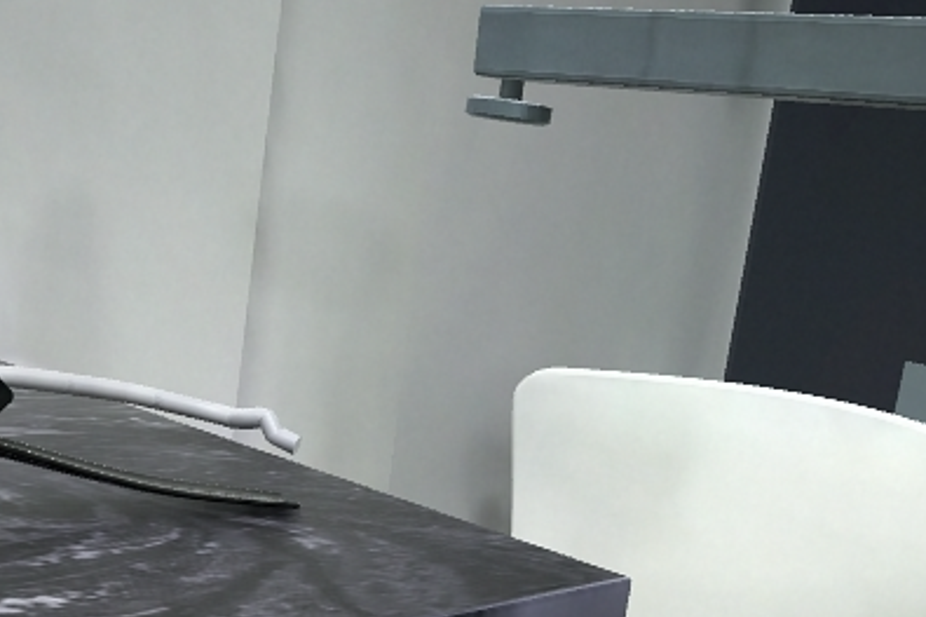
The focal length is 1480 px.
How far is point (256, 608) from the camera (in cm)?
40.4
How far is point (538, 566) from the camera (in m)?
0.484
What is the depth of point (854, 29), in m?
0.513
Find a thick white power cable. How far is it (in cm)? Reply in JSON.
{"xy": [12, 376], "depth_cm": 56.9}
